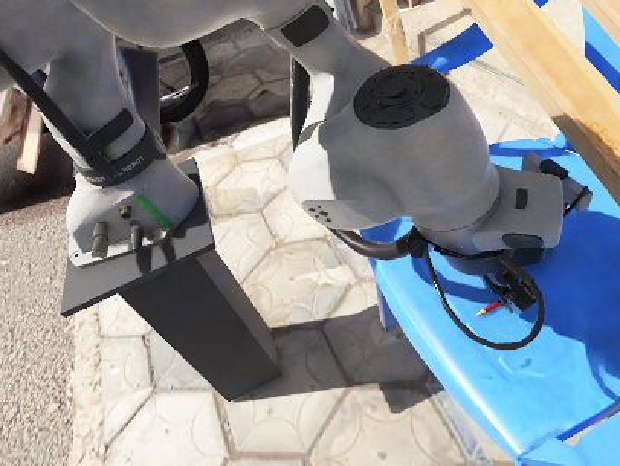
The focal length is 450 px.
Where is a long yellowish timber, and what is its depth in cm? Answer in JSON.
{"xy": [396, 29], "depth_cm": 157.8}
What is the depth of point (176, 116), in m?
2.002
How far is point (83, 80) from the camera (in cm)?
56.9
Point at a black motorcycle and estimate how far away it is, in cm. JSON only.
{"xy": [144, 72], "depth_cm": 164.7}
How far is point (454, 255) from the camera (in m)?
0.408
